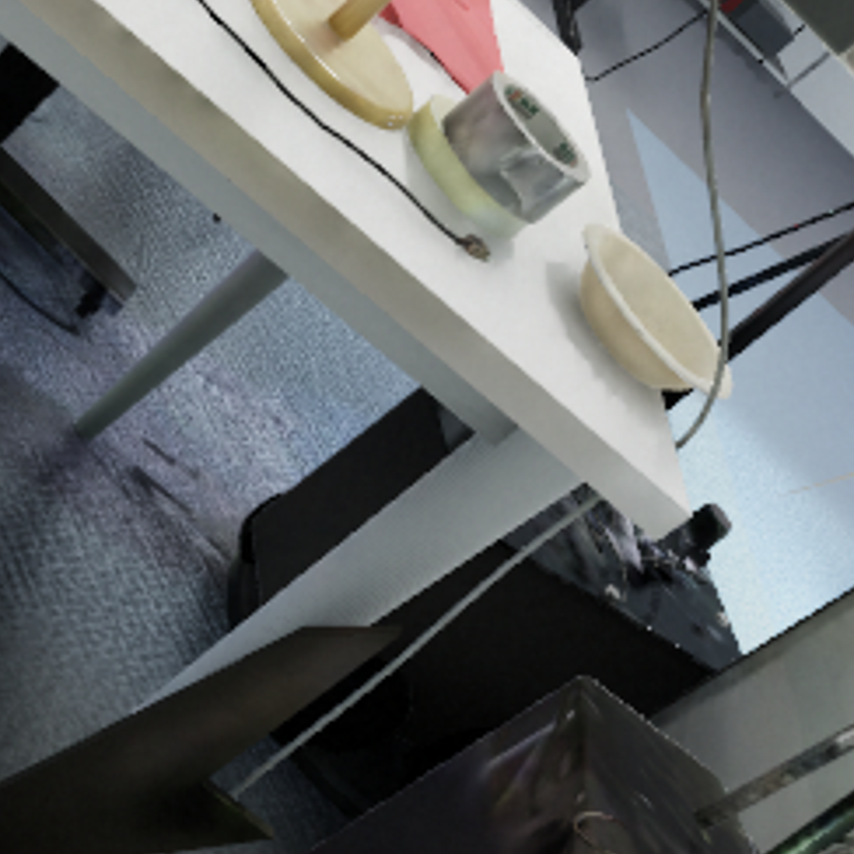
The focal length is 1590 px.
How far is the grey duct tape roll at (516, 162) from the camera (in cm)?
112.0
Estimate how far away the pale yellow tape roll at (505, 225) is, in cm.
115.1
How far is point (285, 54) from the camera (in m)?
1.079
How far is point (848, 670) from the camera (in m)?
1.696
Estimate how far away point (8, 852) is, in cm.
131.6
